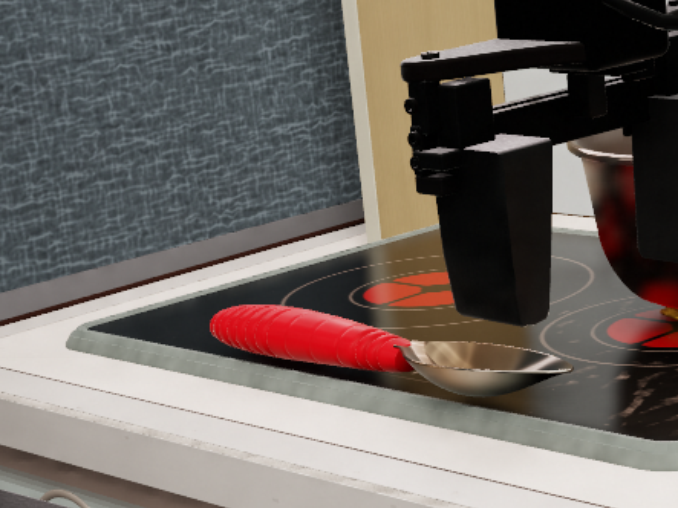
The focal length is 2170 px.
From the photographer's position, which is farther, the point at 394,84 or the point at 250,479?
the point at 394,84

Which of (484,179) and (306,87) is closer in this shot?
(484,179)

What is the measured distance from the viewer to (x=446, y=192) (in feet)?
1.684

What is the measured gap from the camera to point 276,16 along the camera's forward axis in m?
0.889

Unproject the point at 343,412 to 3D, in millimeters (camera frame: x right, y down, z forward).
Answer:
(1, 47, 641)

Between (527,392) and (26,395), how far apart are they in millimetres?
173

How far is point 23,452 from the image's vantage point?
0.712m

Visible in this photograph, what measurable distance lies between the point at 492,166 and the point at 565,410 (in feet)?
0.388

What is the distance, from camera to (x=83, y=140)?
833 mm

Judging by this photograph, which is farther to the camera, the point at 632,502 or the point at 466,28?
the point at 466,28

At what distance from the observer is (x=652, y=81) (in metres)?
0.555

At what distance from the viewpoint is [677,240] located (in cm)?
56.0

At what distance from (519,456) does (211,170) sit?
0.323m

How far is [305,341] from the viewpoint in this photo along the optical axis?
2.171 ft

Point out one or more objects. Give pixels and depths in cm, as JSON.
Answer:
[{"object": "spoon", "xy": [478, 360], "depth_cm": 63.1}]

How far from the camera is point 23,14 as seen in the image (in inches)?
31.91

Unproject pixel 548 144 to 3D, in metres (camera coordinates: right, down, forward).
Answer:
(0.049, -0.026, 0.510)

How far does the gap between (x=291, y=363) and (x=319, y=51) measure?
0.827 feet
